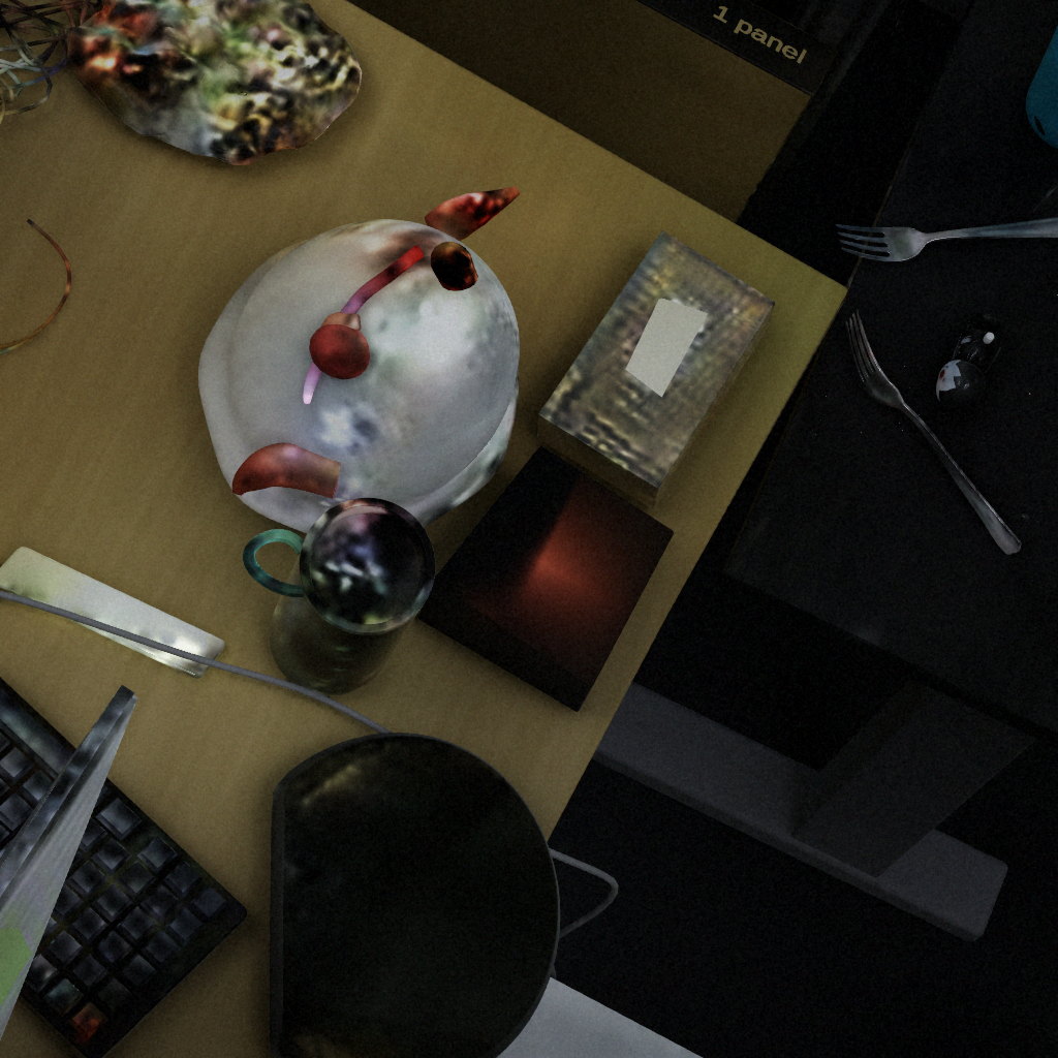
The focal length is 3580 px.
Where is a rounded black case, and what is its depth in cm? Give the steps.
Position in the image: (424, 912)
Endpoints: (270, 895), (558, 895)
Size in the image = 558 - 270 = 288 px
True size: about 16.5 cm
Depth = focal length * true size / size in the image = 3580 * 16.5 / 288 = 205.1 cm
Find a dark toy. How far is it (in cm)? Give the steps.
Position in the image: (973, 344)
Endpoints: (948, 408), (994, 317)
Size in the image = sqrt((994 - 948)^2 + (408 - 317)^2) = 102 px
True size: about 6.7 cm
Depth = focal length * true size / size in the image = 3580 * 6.7 / 102 = 235.2 cm
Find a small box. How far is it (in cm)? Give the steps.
Position in the image: (716, 317)
Endpoints: (590, 471), (719, 265)
Size in the image = sqrt((719 - 590)^2 + (471 - 265)^2) = 243 px
True size: about 15.6 cm
Depth = focal length * true size / size in the image = 3580 * 15.6 / 243 = 229.8 cm
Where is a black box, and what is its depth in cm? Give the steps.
Position in the image: (545, 567)
Endpoints: (495, 664), (601, 484)
Size in the image = sqrt((601 - 495)^2 + (664 - 484)^2) = 209 px
True size: about 12.6 cm
Depth = focal length * true size / size in the image = 3580 * 12.6 / 209 = 215.8 cm
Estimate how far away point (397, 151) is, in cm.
227.1
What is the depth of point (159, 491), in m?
2.160
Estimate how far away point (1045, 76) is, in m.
2.351
